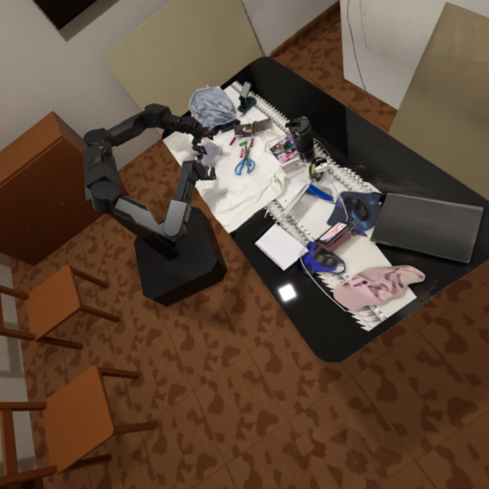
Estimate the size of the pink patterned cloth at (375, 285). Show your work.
True span ≈ 31.7 cm
Opposite edges: (339, 302), (414, 267)
Apparent span = sqrt((414 - 339)^2 + (302 - 267)^2) = 83 px
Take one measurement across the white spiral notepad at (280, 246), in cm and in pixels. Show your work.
True span ≈ 14.7 cm
Opposite edges: (270, 258), (291, 235)
Apparent span = sqrt((291 - 270)^2 + (258 - 235)^2) = 31 px
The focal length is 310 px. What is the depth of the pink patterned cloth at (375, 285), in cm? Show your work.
Distance from the camera = focal length * true span / apparent span = 310 * 31.7 / 83 = 118.4 cm
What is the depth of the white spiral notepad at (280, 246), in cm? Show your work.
Distance from the camera = focal length * true span / apparent span = 310 * 14.7 / 31 = 147.0 cm
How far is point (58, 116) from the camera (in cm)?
271.1
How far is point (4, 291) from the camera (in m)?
2.228
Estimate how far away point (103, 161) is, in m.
1.523
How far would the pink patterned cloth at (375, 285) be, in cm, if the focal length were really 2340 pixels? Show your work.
Distance from the camera = focal length * true span / apparent span = 2340 * 31.7 / 83 = 893.7 cm
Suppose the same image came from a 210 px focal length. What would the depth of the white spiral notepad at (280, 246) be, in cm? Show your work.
Distance from the camera = focal length * true span / apparent span = 210 * 14.7 / 31 = 99.6 cm
